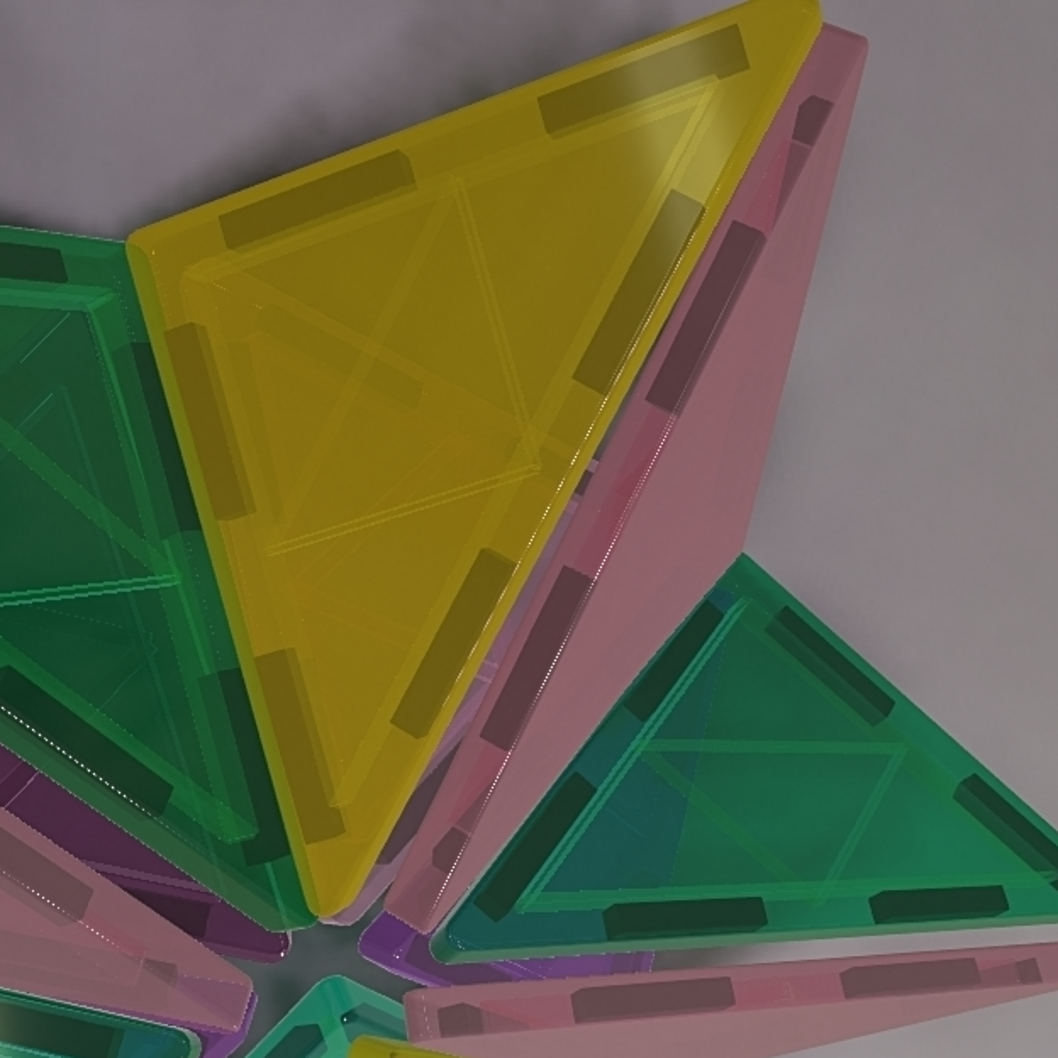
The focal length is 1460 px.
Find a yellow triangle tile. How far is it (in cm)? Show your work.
Location: (468, 255)
Endpoints: (139, 229), (585, 467)
Size in the image = √((585 − 139)² + (467 − 229)²) = 506 px
Physical size ≈ 5.1 cm
Distance from the camera = focal length × physical size / size in the image = 1460 × 5.1 / 506 = 14.7 cm
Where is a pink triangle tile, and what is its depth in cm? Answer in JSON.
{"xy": [701, 392], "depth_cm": 14.7}
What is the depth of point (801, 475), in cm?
20.3
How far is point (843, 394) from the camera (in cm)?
20.2
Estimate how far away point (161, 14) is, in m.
0.148
